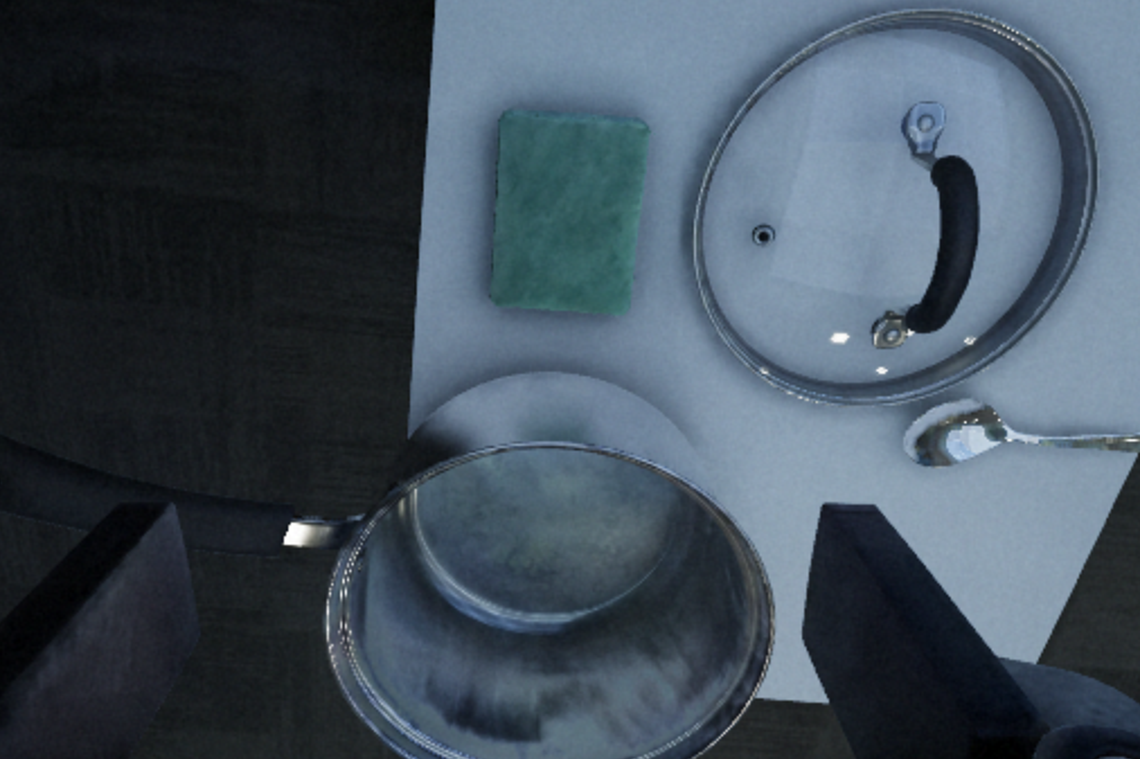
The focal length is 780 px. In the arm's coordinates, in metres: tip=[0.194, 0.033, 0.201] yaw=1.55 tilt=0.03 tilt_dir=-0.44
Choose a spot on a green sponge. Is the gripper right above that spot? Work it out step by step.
Green sponge: pixel (548, 199)
Where the gripper would land: (530, 215)
Error right in the picture ≈ 0.008 m
Error up in the picture ≈ 0.007 m
Picture right, in the arm's axes = (cos(yaw), sin(yaw)) = (cos(1.55), sin(1.55)) = (0.021, 1.000)
Picture up, in the arm's axes = (-sin(yaw), cos(yaw)) = (-1.000, 0.021)
Move = error right × picture right + error up × picture up = 0.008 × (0.021, 1.000) + 0.007 × (-1.000, 0.021) = (-0.007, 0.008) m
New position = tip + move = (0.194, 0.033) + (-0.007, 0.008) = (0.187, 0.041) m
Distance to move = √((-0.007)² + 0.008²) = 0.011 m
Lined up (within 0.02 m)? 0.011 < 0.02, so yes
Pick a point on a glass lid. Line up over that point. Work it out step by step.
Glass lid: pixel (821, 226)
Where the gripper would land: (530, 215)
Error right in the picture ≈ 0.118 m
Error up in the picture ≈ -0.003 m
Picture right, in the arm's axes = (cos(yaw), sin(yaw)) = (cos(1.55), sin(1.55)) = (0.021, 1.000)
Picture up, in the arm's axes = (-sin(yaw), cos(yaw)) = (-1.000, 0.021)
Move = error right × picture right + error up × picture up = 0.118 × (0.021, 1.000) + (-0.003) × (-1.000, 0.021) = (0.005, 0.118) m
New position = tip + move = (0.194, 0.033) + (0.005, 0.118) = (0.199, 0.151) m
Distance to move = √(0.005² + 0.118²) = 0.118 m
Lined up before moving (within 0.02 m)? 0.118 ≥ 0.02, so no
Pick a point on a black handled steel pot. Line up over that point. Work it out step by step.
Black handled steel pot: pixel (564, 582)
Where the gripper would land: (530, 215)
Error right in the picture ≈ 0.018 m
Error up in the picture ≈ -0.195 m
Picture right, in the arm's axes = (cos(yaw), sin(yaw)) = (cos(1.55), sin(1.55)) = (0.021, 1.000)
Picture up, in the arm's axes = (-sin(yaw), cos(yaw)) = (-1.000, 0.021)
Move = error right × picture right + error up × picture up = 0.018 × (0.021, 1.000) + (-0.195) × (-1.000, 0.021) = (0.195, 0.014) m
New position = tip + move = (0.194, 0.033) + (0.195, 0.014) = (0.389, 0.047) m
Distance to move = √(0.195² + 0.014²) = 0.196 m
Lined up before moving (within 0.02 m)? 0.196 ≥ 0.02, so no
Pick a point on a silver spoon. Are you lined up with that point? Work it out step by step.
Silver spoon: pixel (947, 438)
Where the gripper would land: (530, 215)
Error right in the picture ≈ 0.202 m
Error up in the picture ≈ -0.110 m
Picture right, in the arm's axes = (cos(yaw), sin(yaw)) = (cos(1.55), sin(1.55)) = (0.021, 1.000)
Picture up, in the arm's axes = (-sin(yaw), cos(yaw)) = (-1.000, 0.021)
Move = error right × picture right + error up × picture up = 0.202 × (0.021, 1.000) + (-0.110) × (-1.000, 0.021) = (0.114, 0.200) m
New position = tip + move = (0.194, 0.033) + (0.114, 0.200) = (0.308, 0.233) m
Distance to move = √(0.114² + 0.200²) = 0.230 m
Lined up (within 0.02 m)? 0.230 ≥ 0.02, so no
